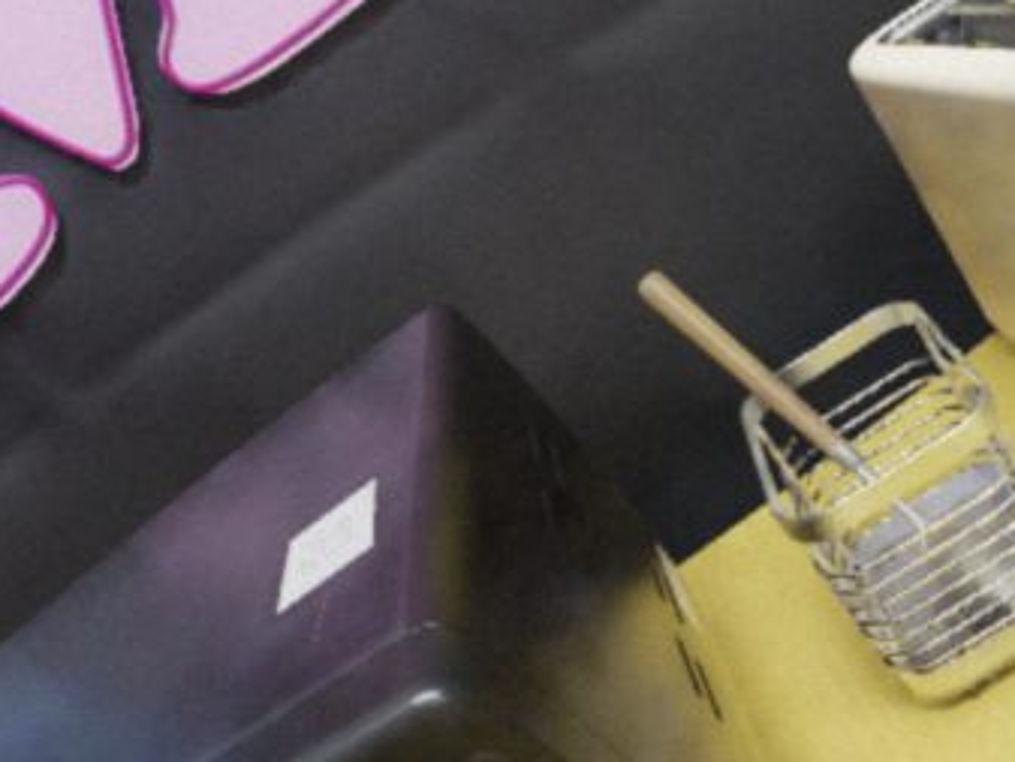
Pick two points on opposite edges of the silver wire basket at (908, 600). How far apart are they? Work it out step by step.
Physical span: about 7.5 cm
Edge pixels: (816, 569), (1014, 441)
Span in the image = sqrt((1014 - 816)^2 + (569 - 441)^2) = 236 px
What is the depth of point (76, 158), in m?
0.49
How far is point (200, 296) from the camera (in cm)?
53.1
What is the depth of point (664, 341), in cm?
63.2
